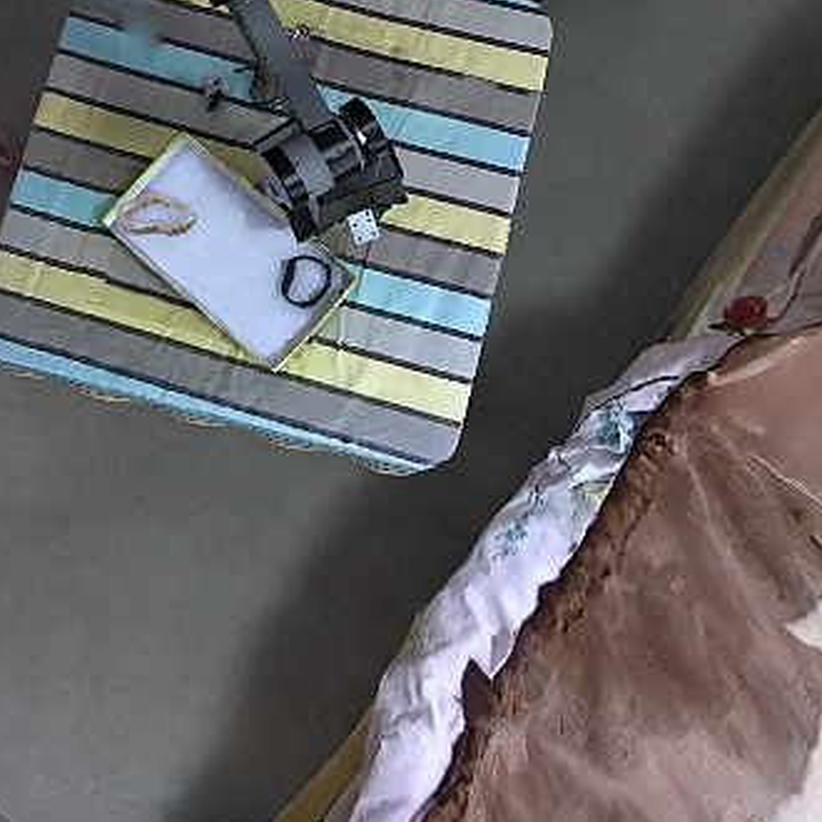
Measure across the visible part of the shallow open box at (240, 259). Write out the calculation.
True span ≈ 28.9 cm
Edge pixels: (142, 175), (318, 326)
Apparent span = √((318 - 142)² + (326 - 175)²) = 232 px
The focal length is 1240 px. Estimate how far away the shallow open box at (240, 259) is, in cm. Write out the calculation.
Distance from the camera = focal length · true span / apparent span = 1240 · 28.9 / 232 = 154.5 cm
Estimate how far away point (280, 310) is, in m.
1.502
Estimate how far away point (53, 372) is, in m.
1.505
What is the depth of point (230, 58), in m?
1.572
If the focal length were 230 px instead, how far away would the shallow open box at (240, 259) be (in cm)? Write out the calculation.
Distance from the camera = focal length · true span / apparent span = 230 · 28.9 / 232 = 28.7 cm
